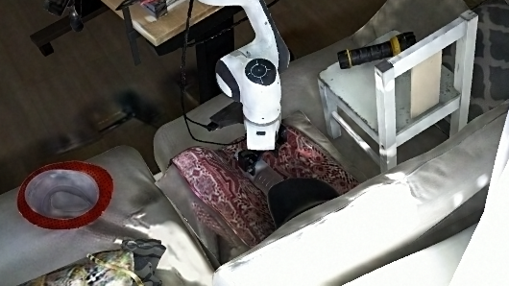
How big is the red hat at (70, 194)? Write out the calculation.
Actual size ≈ 25.8 cm
Edge pixels: (17, 194), (112, 194)
Apparent size = 112 − 17 = 95 px
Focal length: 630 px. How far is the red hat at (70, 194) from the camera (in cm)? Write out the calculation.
Depth = focal length × actual size ÷ apparent size = 630 × 25.8 ÷ 95 = 171.1 cm
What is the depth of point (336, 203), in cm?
131.8
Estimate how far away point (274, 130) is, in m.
1.42
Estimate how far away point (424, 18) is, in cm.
190.2
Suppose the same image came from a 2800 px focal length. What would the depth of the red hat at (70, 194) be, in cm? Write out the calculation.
Depth = focal length × actual size ÷ apparent size = 2800 × 25.8 ÷ 95 = 760.4 cm
